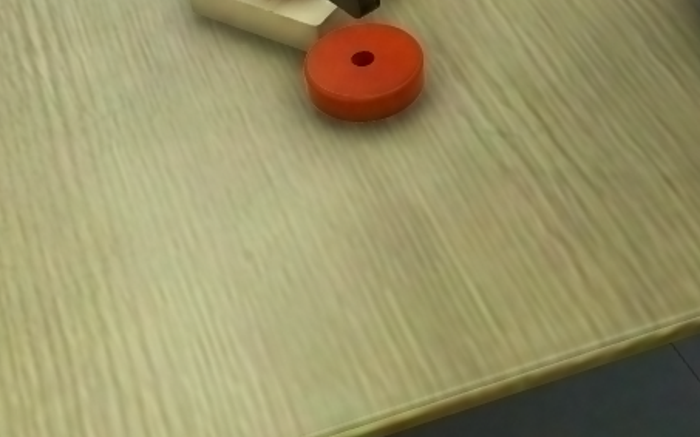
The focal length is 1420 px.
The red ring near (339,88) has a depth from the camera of 421 mm.
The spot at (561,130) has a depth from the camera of 414 mm.
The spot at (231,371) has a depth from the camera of 365 mm.
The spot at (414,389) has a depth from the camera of 355 mm.
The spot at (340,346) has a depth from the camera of 367 mm.
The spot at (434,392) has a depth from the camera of 353 mm.
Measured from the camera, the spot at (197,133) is 430 mm away.
